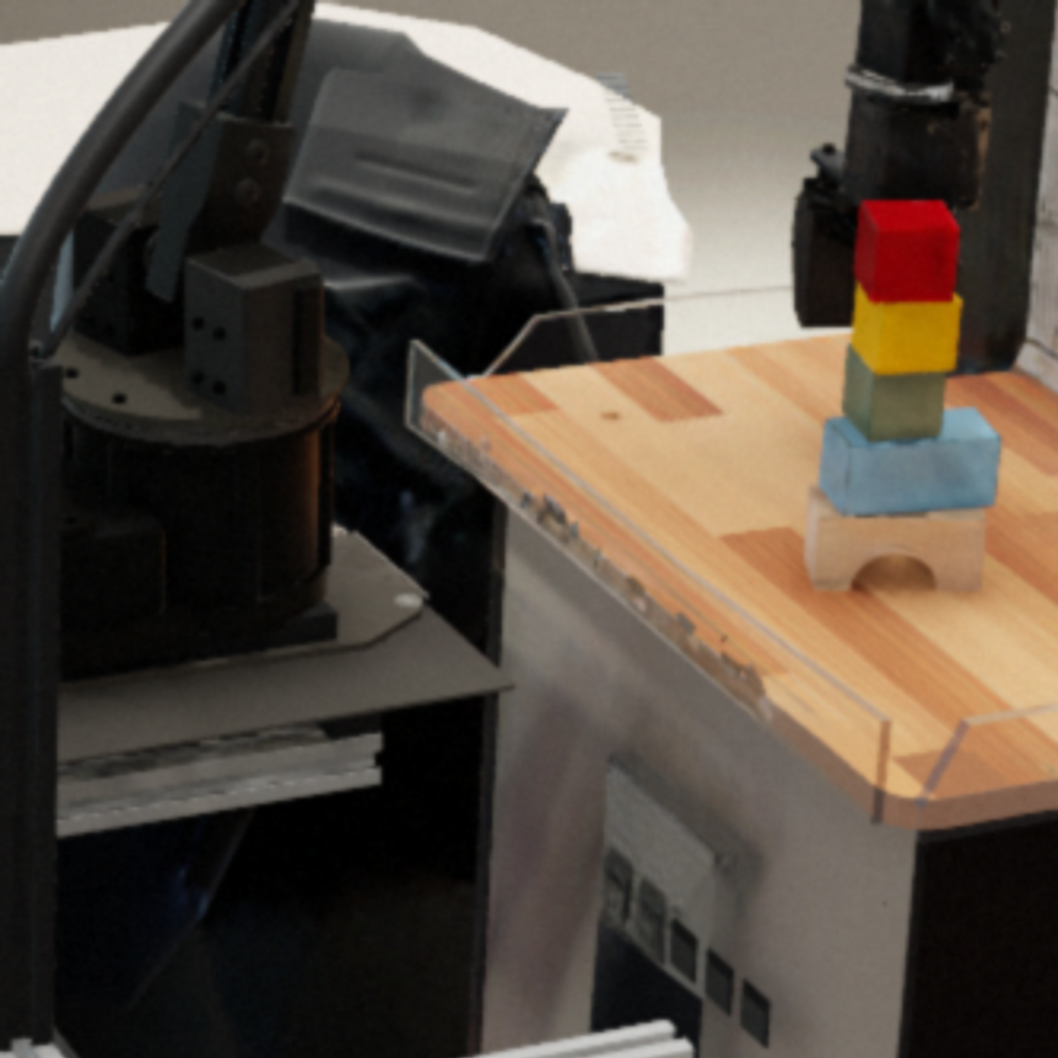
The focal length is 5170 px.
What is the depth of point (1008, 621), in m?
1.890
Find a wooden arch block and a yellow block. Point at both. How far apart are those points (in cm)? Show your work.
Wooden arch block: at (957, 535), depth ~ 190.0 cm
Yellow block: at (900, 338), depth ~ 186.3 cm
Gap across the image ~ 7.4 cm
Depth gap = 190.0 - 186.3 = 3.7 cm
Straight-line distance = sqrt(gap across the image**2 + depth gap**2) = sqrt(7.4**2 + 3.7**2) = 8.3 cm
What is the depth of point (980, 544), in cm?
190.3
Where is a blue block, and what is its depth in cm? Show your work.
Pixel: (916, 465)
Opposite edges: (820, 468), (1000, 455)
Span in pixels = sqrt((1000 - 820)**2 + (468 - 455)**2) = 180 px
True span ~ 6.6 cm
Depth = focal length * true span / span in pixels = 5170 * 6.6 / 180 = 189.6 cm
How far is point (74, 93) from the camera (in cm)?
246.8
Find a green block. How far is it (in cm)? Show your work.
Pixel: (872, 417)
Opposite edges: (842, 390), (942, 399)
Span in pixels = sqrt((942 - 842)**2 + (399 - 390)**2) = 100 px
True span ~ 3.8 cm
Depth = focal length * true span / span in pixels = 5170 * 3.8 / 100 = 196.5 cm
